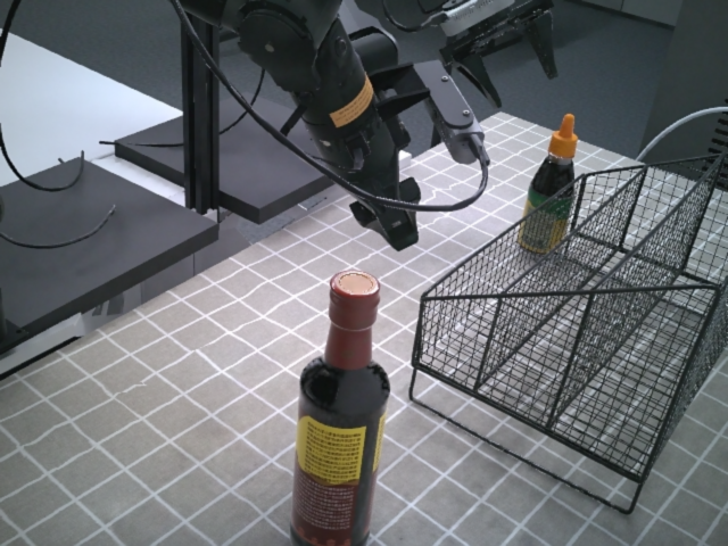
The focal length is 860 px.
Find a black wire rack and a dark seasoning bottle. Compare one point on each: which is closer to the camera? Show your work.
Black wire rack: pixel (681, 399), depth: about 70.5 cm
Dark seasoning bottle: pixel (342, 485), depth: about 60.3 cm
Comparison: 60.3 < 70.5
Closer to the camera: dark seasoning bottle
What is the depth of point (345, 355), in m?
0.559
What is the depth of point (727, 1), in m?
1.294
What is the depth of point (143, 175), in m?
1.122
